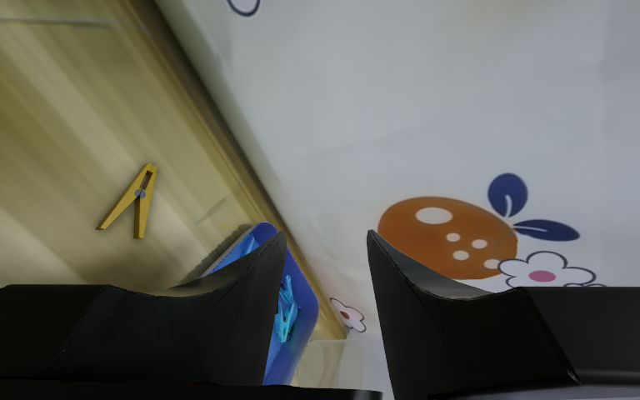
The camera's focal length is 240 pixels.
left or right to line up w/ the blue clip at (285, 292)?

Left

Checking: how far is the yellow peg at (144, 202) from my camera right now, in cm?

Approx. 22.5 centimetres

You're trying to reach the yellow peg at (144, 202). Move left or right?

Left

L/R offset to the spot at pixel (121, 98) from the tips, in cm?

Left by 19.9 centimetres

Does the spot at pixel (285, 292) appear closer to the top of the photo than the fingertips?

No

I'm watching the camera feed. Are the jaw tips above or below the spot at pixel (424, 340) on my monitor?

Above

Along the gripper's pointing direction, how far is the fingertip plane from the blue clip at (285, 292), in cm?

Approx. 4.7 centimetres

